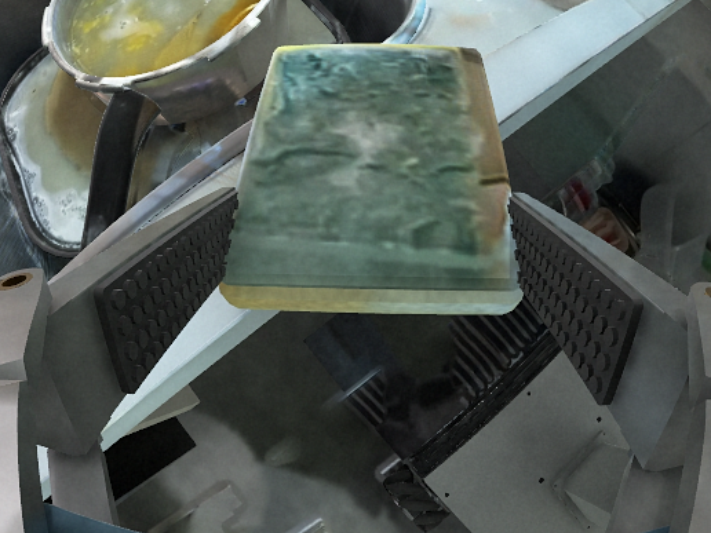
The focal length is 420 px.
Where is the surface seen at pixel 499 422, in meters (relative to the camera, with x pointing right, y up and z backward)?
(0.287, -0.313, -0.778)

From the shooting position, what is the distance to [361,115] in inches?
5.24

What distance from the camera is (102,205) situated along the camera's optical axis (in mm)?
253

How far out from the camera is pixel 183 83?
0.281 meters

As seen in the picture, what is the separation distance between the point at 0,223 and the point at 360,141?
366mm

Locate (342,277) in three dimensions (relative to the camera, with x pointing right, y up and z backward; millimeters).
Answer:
(-3, -3, -108)

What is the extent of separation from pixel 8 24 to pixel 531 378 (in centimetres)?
103.6

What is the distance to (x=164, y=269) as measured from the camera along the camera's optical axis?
0.075 meters

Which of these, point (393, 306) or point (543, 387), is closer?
point (393, 306)

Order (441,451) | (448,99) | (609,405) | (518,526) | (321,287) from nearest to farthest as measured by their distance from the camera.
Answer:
1. (609,405)
2. (321,287)
3. (448,99)
4. (518,526)
5. (441,451)

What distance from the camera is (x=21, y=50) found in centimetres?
33.7

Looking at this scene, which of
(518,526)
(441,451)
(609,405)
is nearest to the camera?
(609,405)

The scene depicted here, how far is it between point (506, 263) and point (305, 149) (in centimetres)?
6.9

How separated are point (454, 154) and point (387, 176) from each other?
2.2 cm

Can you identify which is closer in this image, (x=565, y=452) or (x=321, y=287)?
(x=321, y=287)

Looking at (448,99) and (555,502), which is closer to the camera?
(448,99)

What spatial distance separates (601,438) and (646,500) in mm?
943

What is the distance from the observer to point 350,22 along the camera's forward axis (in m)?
0.382

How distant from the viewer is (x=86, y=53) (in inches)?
11.08

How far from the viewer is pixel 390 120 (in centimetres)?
13.1

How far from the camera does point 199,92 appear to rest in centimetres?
30.4

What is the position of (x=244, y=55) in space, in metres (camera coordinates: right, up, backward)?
(-0.088, 0.165, -0.298)

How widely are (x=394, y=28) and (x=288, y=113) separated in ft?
0.809
